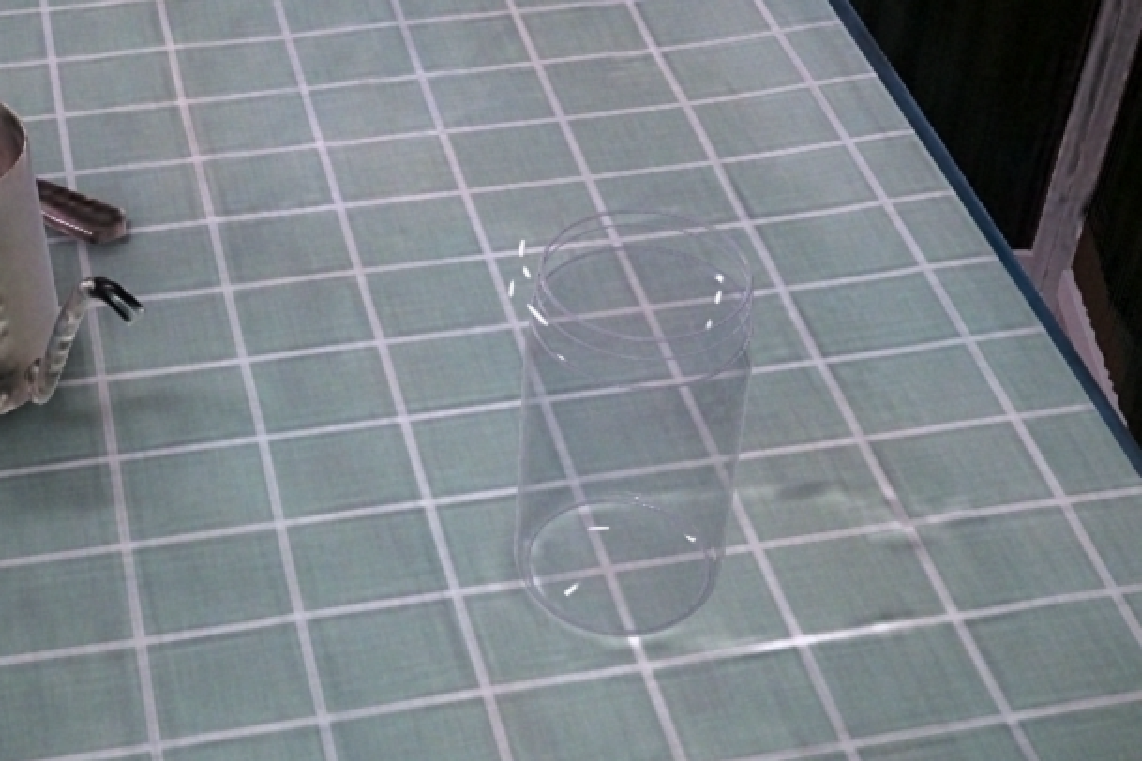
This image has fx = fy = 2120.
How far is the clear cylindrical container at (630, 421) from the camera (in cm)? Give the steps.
Actual size: about 6.0 cm
Opposite edges: (521, 416), (744, 428)
Size in pixels = sqrt((744 - 521)^2 + (428 - 416)^2) = 223 px
Depth = focal length * actual size / size in pixels = 2120 * 6.0 / 223 = 57.0 cm
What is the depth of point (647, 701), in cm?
59.5
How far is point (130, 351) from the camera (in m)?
0.706
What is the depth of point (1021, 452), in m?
0.671
